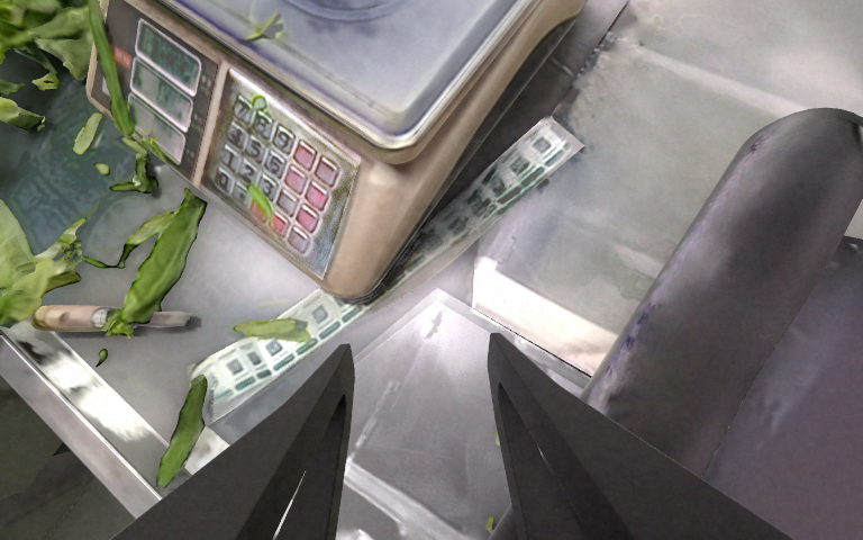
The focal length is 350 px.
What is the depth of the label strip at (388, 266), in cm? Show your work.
Real size ≈ 36.2 cm
Edge pixels: (205, 395), (574, 137)
Apparent size = √((574 − 205)² + (395 − 137)²) = 450 px
Depth = focal length × real size ÷ apparent size = 350 × 36.2 ÷ 450 = 28.2 cm
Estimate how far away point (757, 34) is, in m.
0.295
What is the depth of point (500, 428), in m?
0.099
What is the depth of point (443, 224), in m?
0.288
